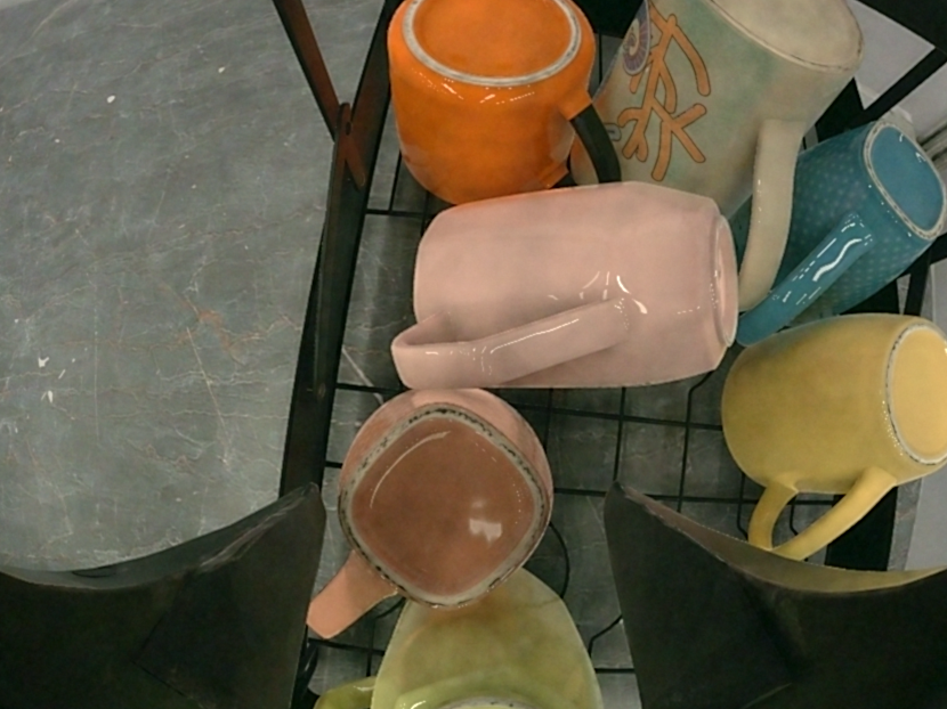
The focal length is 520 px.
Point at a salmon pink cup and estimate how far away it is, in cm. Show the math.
Pixel: (420, 526)
Endpoints: (337, 498), (537, 544)
Apparent size = √((537 − 337)² + (544 − 498)²) = 205 px
Physical size ≈ 5.4 cm
Distance from the camera = focal length × physical size ÷ apparent size = 520 × 5.4 ÷ 205 = 13.7 cm
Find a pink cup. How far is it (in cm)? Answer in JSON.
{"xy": [610, 317], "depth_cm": 15.5}
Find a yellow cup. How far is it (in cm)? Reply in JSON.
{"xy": [896, 394], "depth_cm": 13.8}
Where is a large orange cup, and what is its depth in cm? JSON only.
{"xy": [485, 132], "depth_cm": 18.2}
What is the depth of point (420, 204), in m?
0.28
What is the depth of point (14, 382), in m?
0.26
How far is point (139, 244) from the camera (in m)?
0.27
